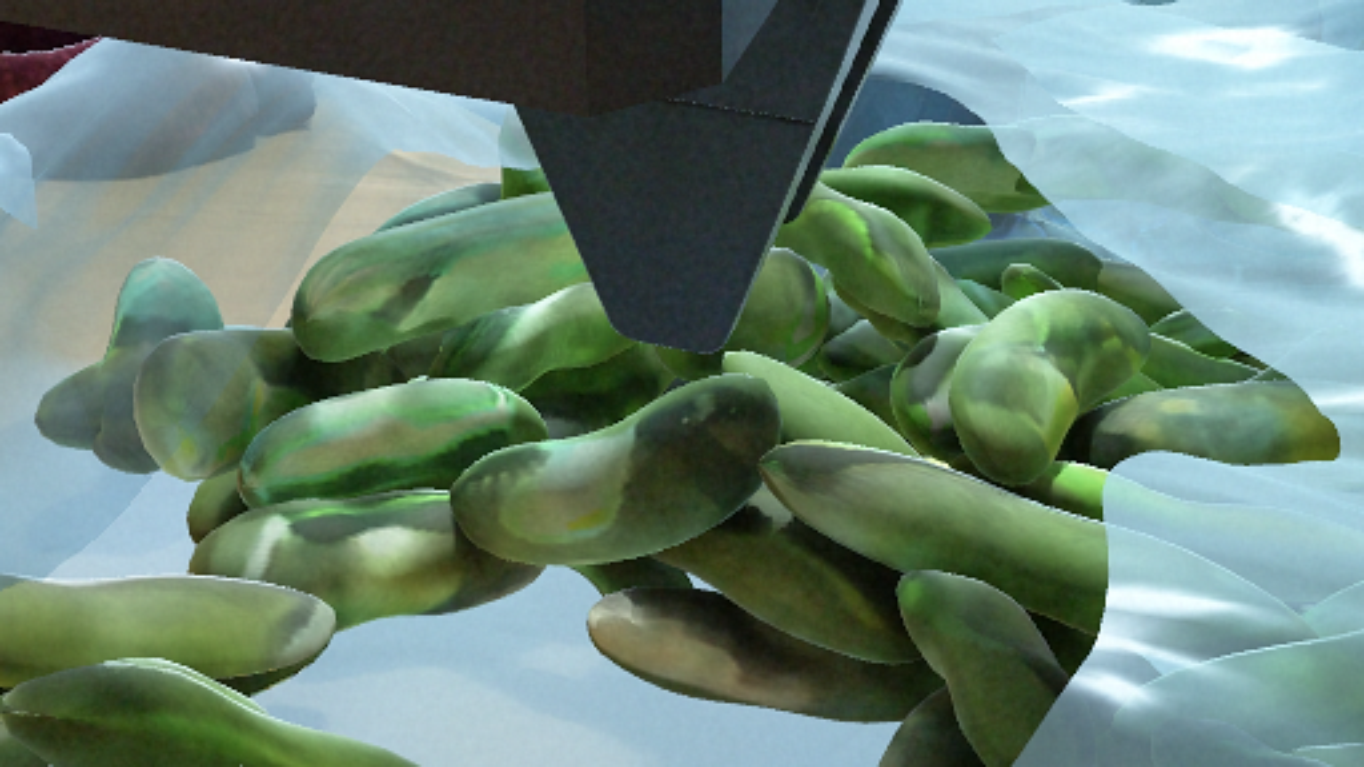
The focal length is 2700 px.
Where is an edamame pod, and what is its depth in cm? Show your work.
Location: (707, 432)
Edges: (469, 539), (780, 430)
Size in pixels = √((780 − 469)² + (539 − 430)²) = 330 px
True size ≈ 3.6 cm
Depth = focal length × true size ÷ size in pixels = 2700 × 3.6 ÷ 330 = 29.5 cm
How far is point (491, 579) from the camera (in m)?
0.287
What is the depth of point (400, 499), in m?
0.287
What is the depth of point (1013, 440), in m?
0.277
